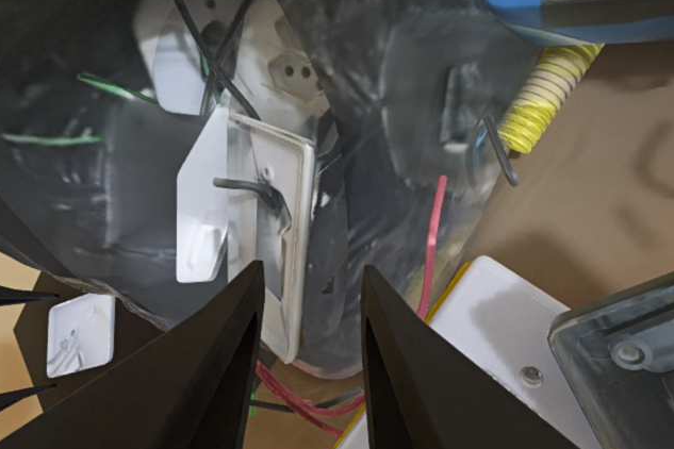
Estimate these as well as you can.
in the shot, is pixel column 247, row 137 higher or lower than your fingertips Higher.
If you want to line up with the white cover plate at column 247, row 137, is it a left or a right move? left
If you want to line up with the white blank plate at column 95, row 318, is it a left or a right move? left
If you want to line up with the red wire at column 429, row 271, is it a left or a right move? right
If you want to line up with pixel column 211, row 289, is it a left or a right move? left
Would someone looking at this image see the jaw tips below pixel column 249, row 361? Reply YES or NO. NO.
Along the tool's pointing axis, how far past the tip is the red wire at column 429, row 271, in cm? 1.9
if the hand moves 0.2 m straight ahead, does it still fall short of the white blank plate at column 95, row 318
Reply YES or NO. NO.
